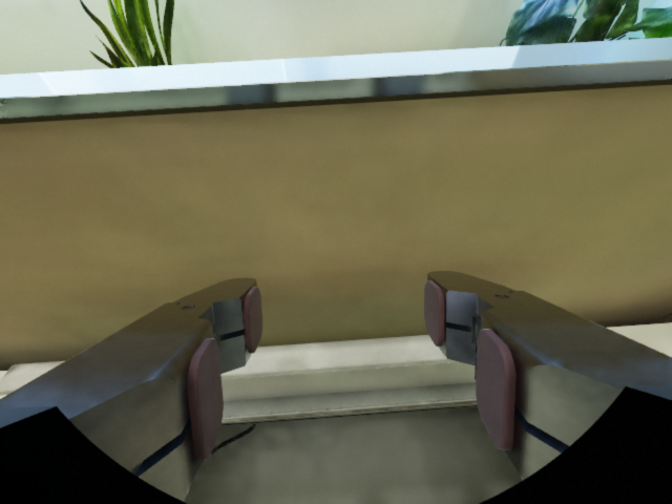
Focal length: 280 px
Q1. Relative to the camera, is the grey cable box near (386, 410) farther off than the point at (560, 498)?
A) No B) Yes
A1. B)

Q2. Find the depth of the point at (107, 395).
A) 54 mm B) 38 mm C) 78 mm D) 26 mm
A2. A)

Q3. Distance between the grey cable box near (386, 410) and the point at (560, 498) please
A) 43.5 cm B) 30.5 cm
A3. B)

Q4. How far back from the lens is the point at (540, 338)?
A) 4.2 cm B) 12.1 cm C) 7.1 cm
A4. C)

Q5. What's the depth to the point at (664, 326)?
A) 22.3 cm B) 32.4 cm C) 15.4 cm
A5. B)

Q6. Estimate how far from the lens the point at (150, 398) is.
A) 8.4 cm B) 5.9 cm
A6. B)

